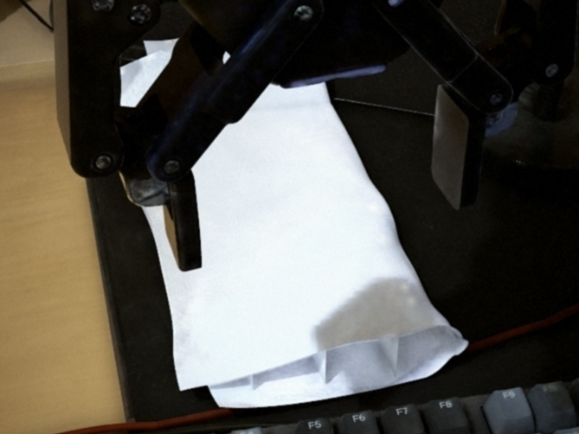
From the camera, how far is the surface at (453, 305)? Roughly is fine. In this image, the depth of the surface at (453, 305) is roughly 54cm.
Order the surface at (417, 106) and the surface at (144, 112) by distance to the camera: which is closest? The nearer to the camera, of the surface at (417, 106) and the surface at (144, 112), is the surface at (144, 112).
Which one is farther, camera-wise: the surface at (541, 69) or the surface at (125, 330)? Between the surface at (541, 69) and the surface at (125, 330), the more distant from the lens is the surface at (125, 330).
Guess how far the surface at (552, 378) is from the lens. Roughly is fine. The scene depth at the surface at (552, 378) is 51cm.
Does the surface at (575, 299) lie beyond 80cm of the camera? no
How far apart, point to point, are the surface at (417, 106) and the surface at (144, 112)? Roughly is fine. The Euclidean distance from the surface at (417, 106) to the surface at (144, 112) measures 41cm.
